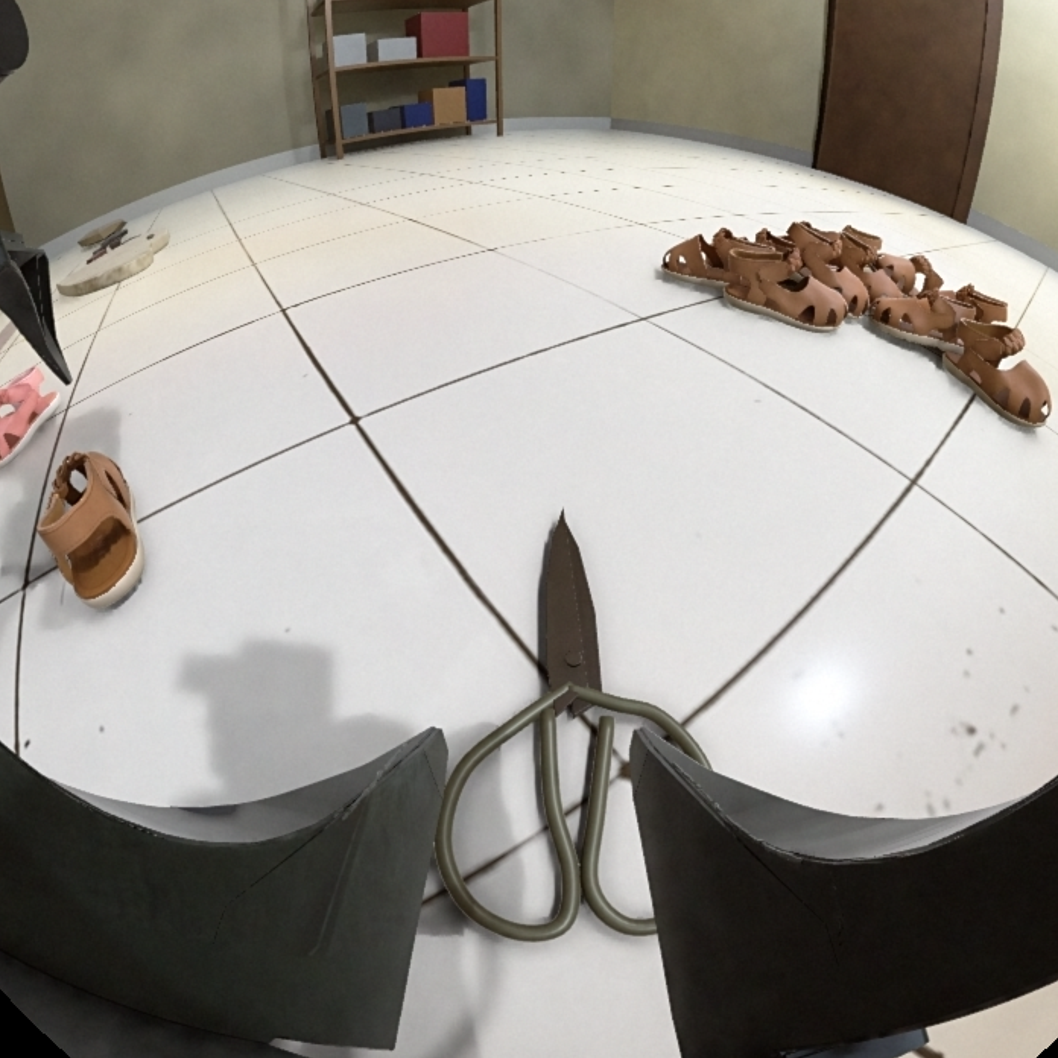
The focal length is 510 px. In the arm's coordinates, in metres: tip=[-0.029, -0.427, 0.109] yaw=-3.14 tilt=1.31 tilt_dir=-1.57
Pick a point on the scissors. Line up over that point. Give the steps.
Scissors: pixel (572, 671)
Where the gripper would land: (541, 804)
Offset right in the picture ~ 0.012 m
Offset up in the picture ~ 0.058 m
Picture right, in the arm's axes = (cos(yaw), sin(yaw)) = (cos(-3.14), sin(-3.14)) = (-1.000, -0.002)
Picture up, in the arm's axes = (-sin(yaw), cos(yaw)) = (0.002, -1.000)
Move = offset right * picture right + offset up * picture up = 0.012 * (-1.000, -0.002) + 0.058 * (0.002, -1.000) = (-0.012, -0.058) m
Goal = tip + move = (-0.029, -0.427) + (-0.012, -0.058) = (-0.041, -0.485) m
Distance to move = sqrt((-0.012)**2 + (-0.058)**2) = 0.059 m
Lined up already (within 0.02 m)? 0.059 >= 0.02, so no
